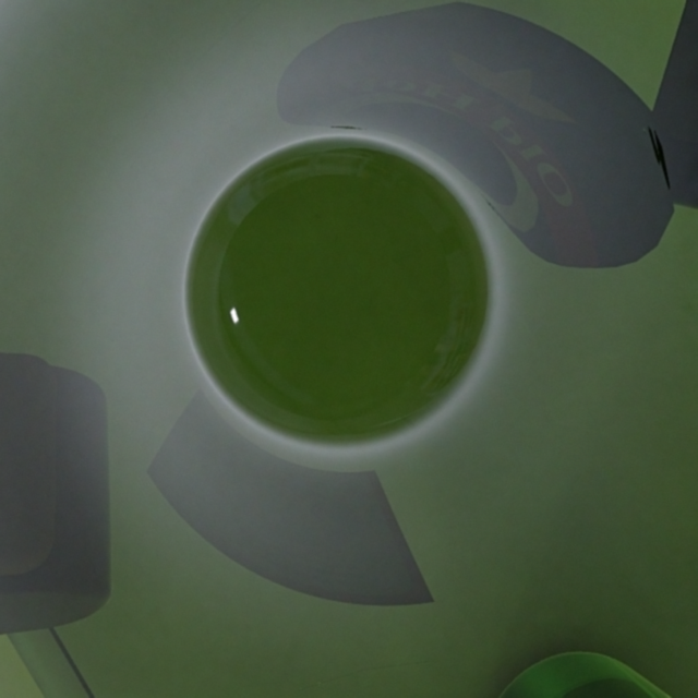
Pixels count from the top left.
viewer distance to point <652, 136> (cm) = 8.4
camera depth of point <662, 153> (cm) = 8.4
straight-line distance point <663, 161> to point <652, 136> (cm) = 0.3
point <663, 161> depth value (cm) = 8.5
